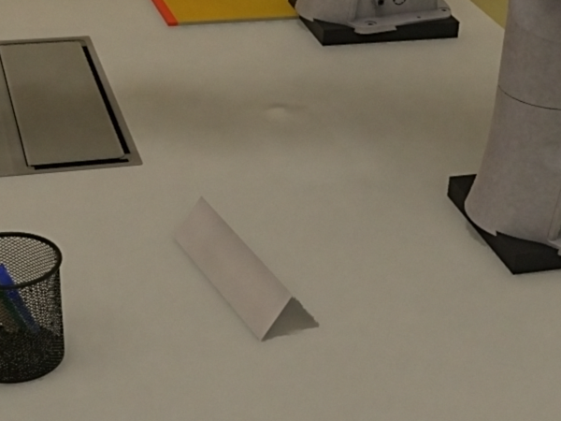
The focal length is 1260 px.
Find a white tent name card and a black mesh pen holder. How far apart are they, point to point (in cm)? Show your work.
White tent name card: at (259, 306), depth ≈ 113.2 cm
Black mesh pen holder: at (24, 352), depth ≈ 102.9 cm
Gap in the image plane ≈ 19.1 cm
Depth gap = 113.2 - 102.9 = 10.3 cm
Straight-line distance = √(gap in the image plane² + depth gap²) = √(19.1² + 10.3²) = 21.7 cm
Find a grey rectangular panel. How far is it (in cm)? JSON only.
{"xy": [53, 121], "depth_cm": 147.6}
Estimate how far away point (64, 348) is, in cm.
107.6
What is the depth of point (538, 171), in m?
1.221
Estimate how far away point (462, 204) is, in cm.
133.4
